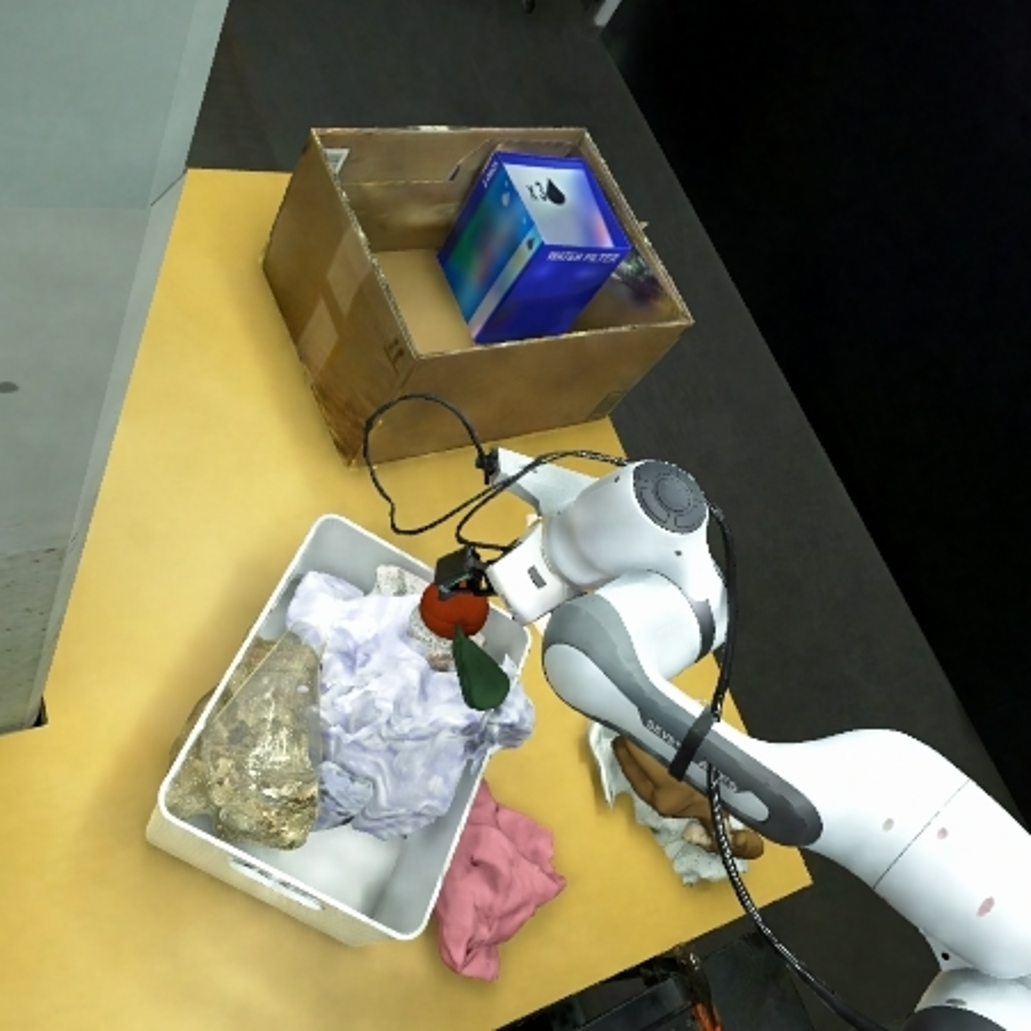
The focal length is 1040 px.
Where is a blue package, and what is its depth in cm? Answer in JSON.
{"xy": [538, 241], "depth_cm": 144.8}
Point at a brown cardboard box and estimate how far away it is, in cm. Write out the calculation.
Pixel: (401, 202)
Edges: (279, 311), (646, 237)
Apparent span = √((646 - 279)² + (311 - 237)²) = 374 px
Physical span ≈ 54.5 cm
Distance = focal length · physical span / apparent span = 1040 · 54.5 / 374 = 151.6 cm
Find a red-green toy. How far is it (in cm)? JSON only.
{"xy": [488, 673], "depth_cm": 114.3}
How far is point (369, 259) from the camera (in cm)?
127.6
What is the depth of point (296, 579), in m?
1.315
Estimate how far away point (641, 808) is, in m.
1.361
